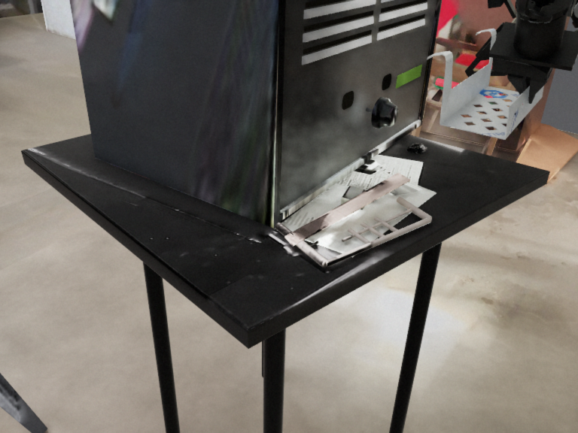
I'm trying to figure out if the point at 512,98 or the point at 148,83 is closer to the camera. Which?
Answer: The point at 148,83.
I'm trying to figure out if the point at 194,39 or the point at 341,142 is closer to the camera. Which?
Answer: The point at 194,39.
I'm trying to figure out if the point at 288,50 or the white perforated metal panel located at 472,91 is closer to the camera. Which?
Answer: The point at 288,50.
how far away is the point at 187,149 from the camera in this shot
Answer: 28.5 inches from the camera.
From where this photo was taken, how far away is the point at 151,122?
Answer: Somewhere near 29.3 inches.
